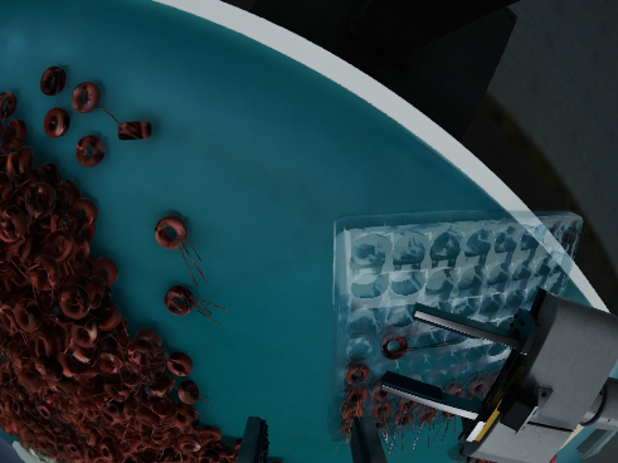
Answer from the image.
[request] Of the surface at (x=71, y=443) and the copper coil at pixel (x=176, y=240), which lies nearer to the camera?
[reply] the copper coil at pixel (x=176, y=240)
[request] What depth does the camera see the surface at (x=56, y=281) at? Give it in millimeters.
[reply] ~160 mm
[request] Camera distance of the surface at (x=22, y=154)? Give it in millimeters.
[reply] ~156 mm
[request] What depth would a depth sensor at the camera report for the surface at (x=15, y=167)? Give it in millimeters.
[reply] ~152 mm
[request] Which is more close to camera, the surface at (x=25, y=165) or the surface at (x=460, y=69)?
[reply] the surface at (x=25, y=165)
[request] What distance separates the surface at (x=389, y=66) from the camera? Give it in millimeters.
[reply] ~567 mm
